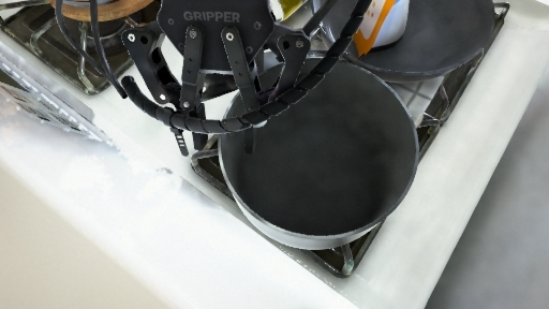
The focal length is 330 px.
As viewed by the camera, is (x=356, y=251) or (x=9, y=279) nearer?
(x=9, y=279)

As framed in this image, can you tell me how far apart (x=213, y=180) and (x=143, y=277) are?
11.74 inches

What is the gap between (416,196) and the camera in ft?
1.219

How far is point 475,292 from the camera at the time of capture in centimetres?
31.6

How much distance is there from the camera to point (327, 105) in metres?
0.362

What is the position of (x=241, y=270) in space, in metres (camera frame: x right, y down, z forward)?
(-0.013, 0.047, 0.131)

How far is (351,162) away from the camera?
0.342 metres

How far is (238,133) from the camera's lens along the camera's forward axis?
328 mm

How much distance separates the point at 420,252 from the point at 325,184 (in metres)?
0.122

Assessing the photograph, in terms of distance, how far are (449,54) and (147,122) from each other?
1.252 feet

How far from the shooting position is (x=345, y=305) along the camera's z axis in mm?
185

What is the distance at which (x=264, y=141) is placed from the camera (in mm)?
356

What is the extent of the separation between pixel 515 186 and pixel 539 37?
226 mm

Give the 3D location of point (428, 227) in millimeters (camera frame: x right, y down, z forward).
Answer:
(165, 79, 349)

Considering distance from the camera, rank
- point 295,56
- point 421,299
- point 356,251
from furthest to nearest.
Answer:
point 356,251, point 421,299, point 295,56

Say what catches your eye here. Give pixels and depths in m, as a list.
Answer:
- grate (504, 4): 0.439 m

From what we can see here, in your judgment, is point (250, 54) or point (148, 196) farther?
point (250, 54)

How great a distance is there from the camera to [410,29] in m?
0.411
